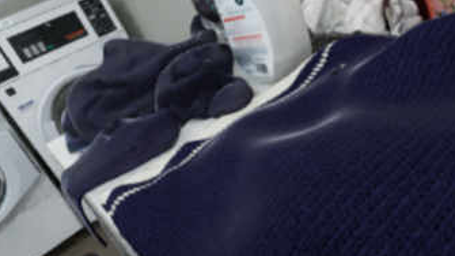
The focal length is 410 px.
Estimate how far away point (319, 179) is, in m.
0.340
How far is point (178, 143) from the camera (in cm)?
66.9
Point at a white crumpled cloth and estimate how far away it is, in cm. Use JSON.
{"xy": [359, 7], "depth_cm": 68.6}
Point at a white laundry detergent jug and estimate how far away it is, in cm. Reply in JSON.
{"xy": [251, 0], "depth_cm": 65.3}
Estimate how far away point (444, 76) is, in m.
0.437
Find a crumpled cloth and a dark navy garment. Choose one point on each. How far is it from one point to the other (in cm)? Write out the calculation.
Crumpled cloth: pixel (395, 10), depth: about 71.1 cm
Dark navy garment: pixel (188, 76), depth: about 70.9 cm
Offset in the image plane: about 38.2 cm
Depth offset = 71.1 - 70.9 = 0.2 cm
Straight-line distance = sqrt(offset in the image plane^2 + depth offset^2) = sqrt(38.2^2 + 0.2^2) = 38.2 cm
